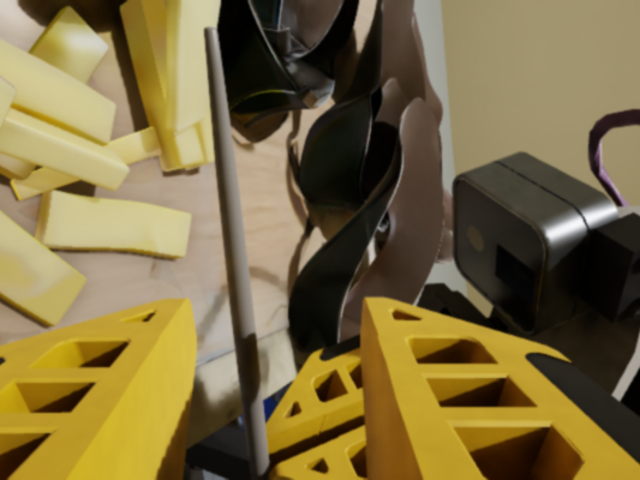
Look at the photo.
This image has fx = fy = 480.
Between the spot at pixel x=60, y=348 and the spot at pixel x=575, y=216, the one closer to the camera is the spot at pixel x=60, y=348.
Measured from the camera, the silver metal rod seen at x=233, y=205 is 9cm away.
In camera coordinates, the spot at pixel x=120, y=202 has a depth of 26cm.
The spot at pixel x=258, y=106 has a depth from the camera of 33cm.
